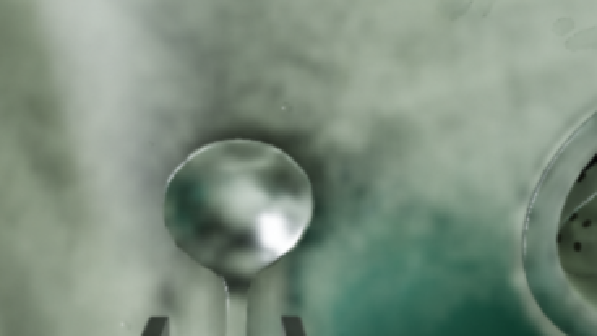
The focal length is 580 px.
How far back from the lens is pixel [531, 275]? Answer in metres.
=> 0.215 metres
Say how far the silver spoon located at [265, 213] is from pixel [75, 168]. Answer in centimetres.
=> 6.2 centimetres
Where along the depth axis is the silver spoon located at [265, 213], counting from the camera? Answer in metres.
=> 0.186 metres
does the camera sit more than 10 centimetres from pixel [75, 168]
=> yep
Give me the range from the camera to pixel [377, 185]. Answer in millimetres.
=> 192 millimetres
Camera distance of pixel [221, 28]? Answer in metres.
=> 0.165 metres
